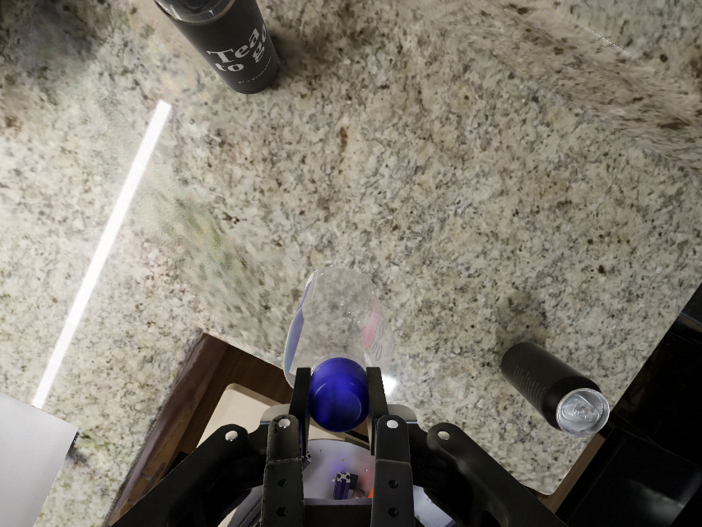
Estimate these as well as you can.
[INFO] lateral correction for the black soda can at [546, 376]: Right.
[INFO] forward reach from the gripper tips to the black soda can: 7.0 inches.
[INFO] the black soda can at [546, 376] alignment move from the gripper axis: Right 9.0 inches, down 4.6 inches.
